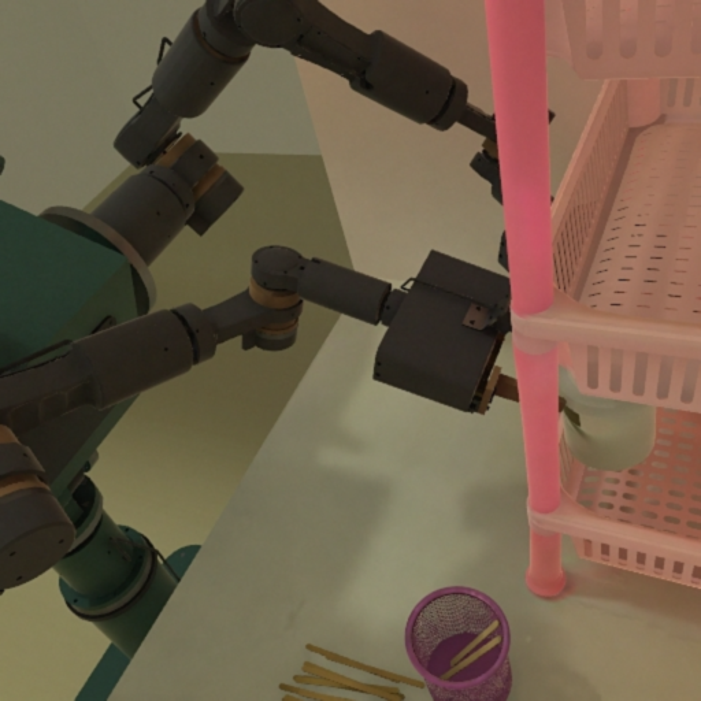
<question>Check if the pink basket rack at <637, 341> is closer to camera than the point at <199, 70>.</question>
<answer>yes</answer>
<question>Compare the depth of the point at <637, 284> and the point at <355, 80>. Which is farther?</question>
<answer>the point at <355, 80></answer>
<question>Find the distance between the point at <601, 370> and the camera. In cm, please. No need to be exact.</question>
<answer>around 50 cm</answer>
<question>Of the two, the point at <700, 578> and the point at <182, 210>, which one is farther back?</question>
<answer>the point at <182, 210></answer>
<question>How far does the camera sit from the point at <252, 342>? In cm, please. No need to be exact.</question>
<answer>around 72 cm</answer>
